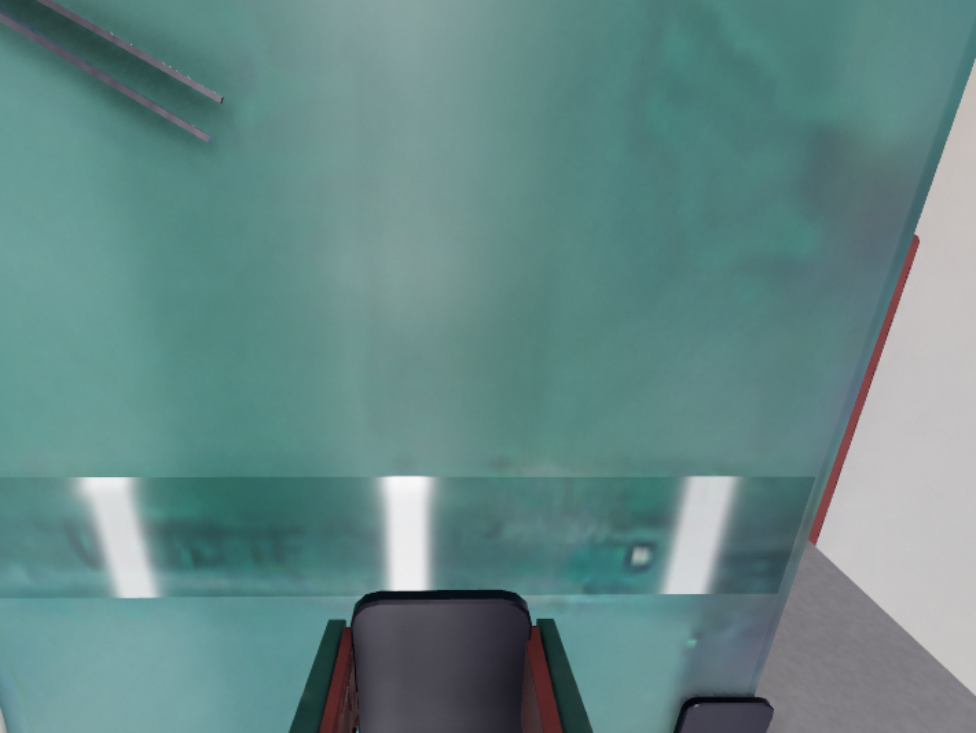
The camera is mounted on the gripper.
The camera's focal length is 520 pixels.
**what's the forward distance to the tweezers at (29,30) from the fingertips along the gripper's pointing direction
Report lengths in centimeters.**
Approximately 4.4 centimeters.

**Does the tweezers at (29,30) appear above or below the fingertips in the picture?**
The tweezers at (29,30) appears above the fingertips in the picture.

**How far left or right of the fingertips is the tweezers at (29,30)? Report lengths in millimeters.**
It comes to 85 millimeters left.

